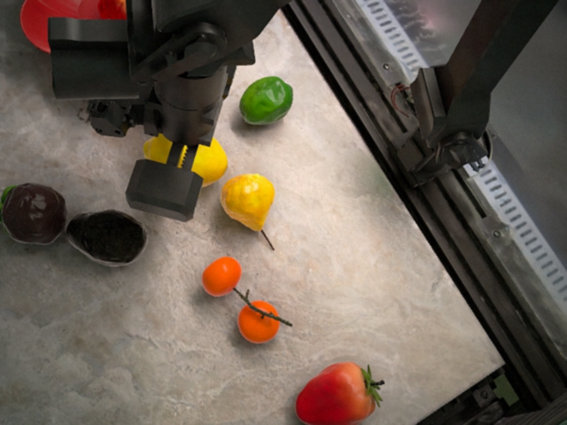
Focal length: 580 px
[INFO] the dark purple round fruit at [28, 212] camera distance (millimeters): 539
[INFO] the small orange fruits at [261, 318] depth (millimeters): 574
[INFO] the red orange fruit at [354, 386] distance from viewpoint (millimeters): 549
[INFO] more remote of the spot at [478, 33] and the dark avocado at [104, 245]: dark avocado at [104, 245]
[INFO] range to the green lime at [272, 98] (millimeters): 648
